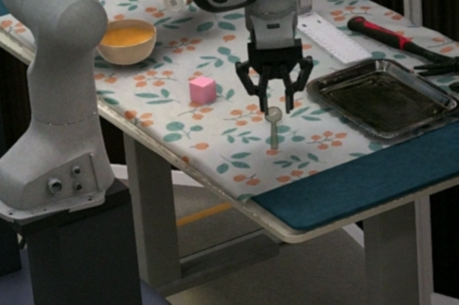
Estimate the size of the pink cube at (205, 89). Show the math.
True size ≈ 4.7 cm
Endpoints: (189, 91), (215, 89)
Size in the image = √((215 - 189)² + (91 - 89)²) = 26 px
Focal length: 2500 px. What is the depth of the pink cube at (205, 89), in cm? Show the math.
Distance = focal length · true size / size in the image = 2500 · 4.7 / 26 = 451.9 cm
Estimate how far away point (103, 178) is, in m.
4.153
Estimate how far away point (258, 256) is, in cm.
535.9
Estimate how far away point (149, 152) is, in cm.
512.7
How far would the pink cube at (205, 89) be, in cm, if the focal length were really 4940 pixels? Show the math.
Distance = focal length · true size / size in the image = 4940 · 4.7 / 26 = 893.0 cm
